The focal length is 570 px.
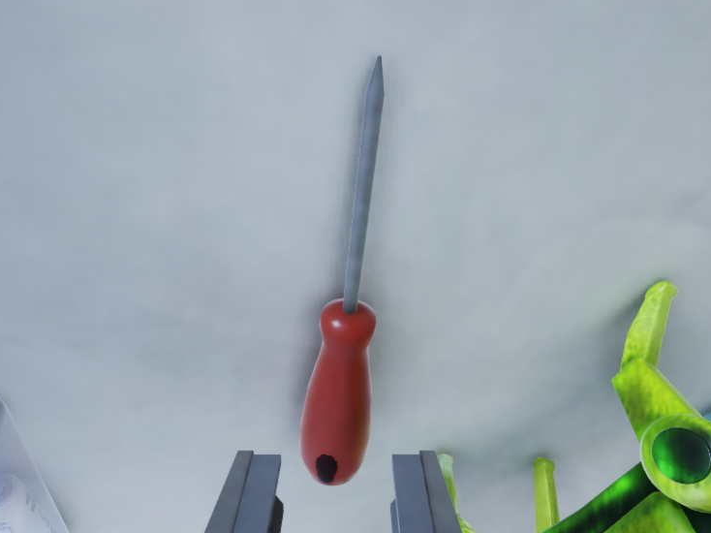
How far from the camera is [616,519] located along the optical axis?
0.171 metres

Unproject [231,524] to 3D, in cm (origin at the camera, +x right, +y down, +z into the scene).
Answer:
(-2.8, 5.8, 12.9)

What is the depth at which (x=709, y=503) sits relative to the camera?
14.3 cm

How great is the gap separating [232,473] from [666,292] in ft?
0.468

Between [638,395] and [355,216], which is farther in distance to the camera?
[638,395]

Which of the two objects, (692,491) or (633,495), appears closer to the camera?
(692,491)

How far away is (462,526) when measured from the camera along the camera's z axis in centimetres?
20.6

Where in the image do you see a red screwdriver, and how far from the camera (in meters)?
[345,436], 0.180 meters

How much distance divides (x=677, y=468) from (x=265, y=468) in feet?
0.352

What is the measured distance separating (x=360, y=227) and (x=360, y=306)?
2.9cm

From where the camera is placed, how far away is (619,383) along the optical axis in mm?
177

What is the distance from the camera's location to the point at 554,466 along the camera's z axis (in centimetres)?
24.7

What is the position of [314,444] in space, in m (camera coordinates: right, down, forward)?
(-0.013, 0.057, 0.184)

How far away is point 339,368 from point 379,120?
0.243 ft

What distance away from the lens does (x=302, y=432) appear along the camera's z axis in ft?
0.617

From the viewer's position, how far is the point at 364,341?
0.162 meters

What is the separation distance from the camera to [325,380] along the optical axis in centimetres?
17.1

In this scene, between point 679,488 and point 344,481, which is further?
point 344,481
